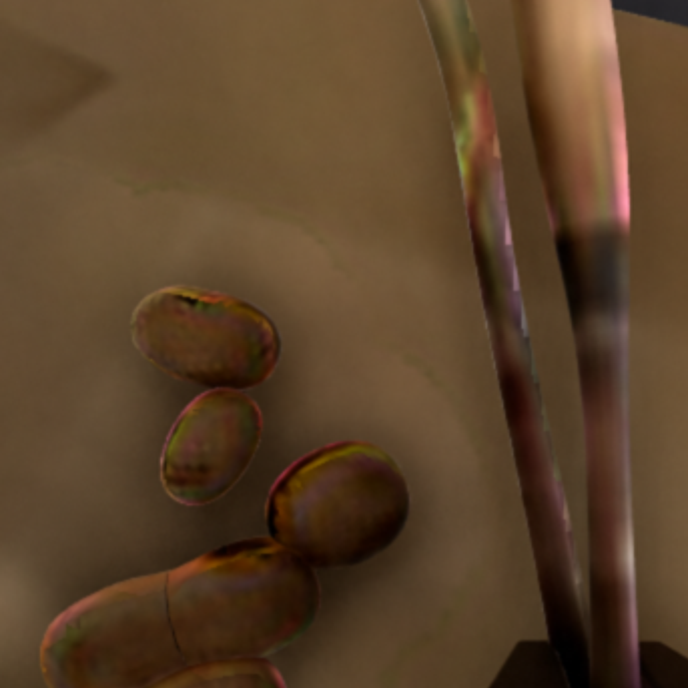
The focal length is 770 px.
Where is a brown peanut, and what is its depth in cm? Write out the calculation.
Position in the image: (81, 656)
Opposite edges: (40, 659), (174, 630)
Apparent span = sqrt((174 - 40)^2 + (659 - 630)^2) = 137 px
Real span: about 1.5 cm
Depth = focal length * real span / apparent span = 770 * 1.5 / 137 = 8.4 cm
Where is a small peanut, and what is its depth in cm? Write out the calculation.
Position in the image: (187, 470)
Opposite edges: (177, 501), (242, 393)
Apparent span = sqrt((242 - 177)^2 + (501 - 393)^2) = 126 px
Real span: about 1.6 cm
Depth = focal length * real span / apparent span = 770 * 1.6 / 126 = 9.8 cm
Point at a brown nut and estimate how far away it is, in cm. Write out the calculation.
Position in the image: (354, 522)
Opposite edges: (273, 538), (403, 473)
Apparent span = sqrt((403 - 273)^2 + (538 - 473)^2) = 145 px
Real span: about 1.7 cm
Depth = focal length * real span / apparent span = 770 * 1.7 / 145 = 9.0 cm
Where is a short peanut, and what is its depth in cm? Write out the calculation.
Position in the image: (241, 339)
Opposite edges: (132, 317), (278, 358)
Apparent span = sqrt((278 - 132)^2 + (358 - 317)^2) = 152 px
Real span: about 2.1 cm
Depth = focal length * real span / apparent span = 770 * 2.1 / 152 = 10.6 cm
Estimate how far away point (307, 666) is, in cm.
9.8
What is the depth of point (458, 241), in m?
0.122
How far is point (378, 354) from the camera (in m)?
0.115
